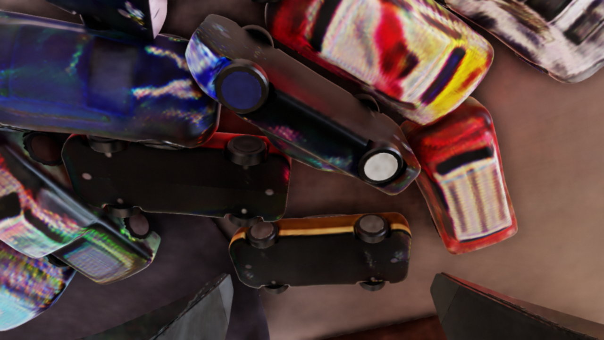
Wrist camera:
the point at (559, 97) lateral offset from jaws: Right by 75 millimeters
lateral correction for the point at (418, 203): Right
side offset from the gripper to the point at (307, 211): Left by 10 millimeters
